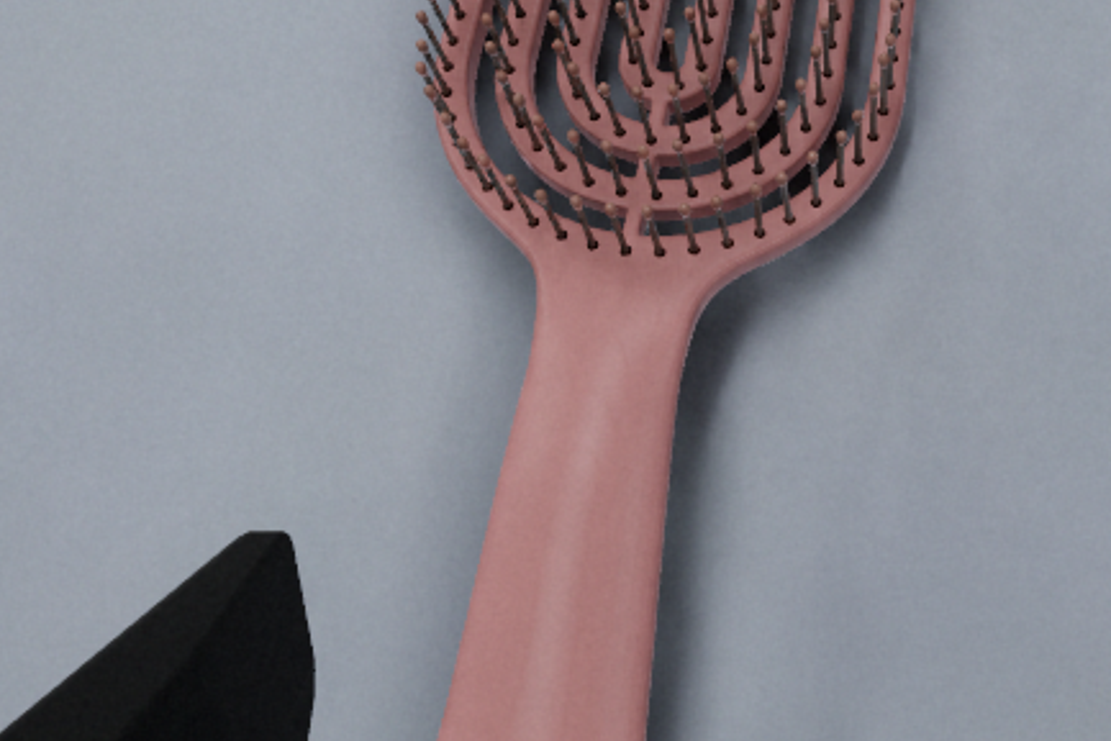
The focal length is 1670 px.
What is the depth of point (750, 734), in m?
0.22
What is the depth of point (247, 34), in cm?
26.4
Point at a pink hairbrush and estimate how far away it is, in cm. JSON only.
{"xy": [529, 601], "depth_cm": 20.6}
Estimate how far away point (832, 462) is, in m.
0.24
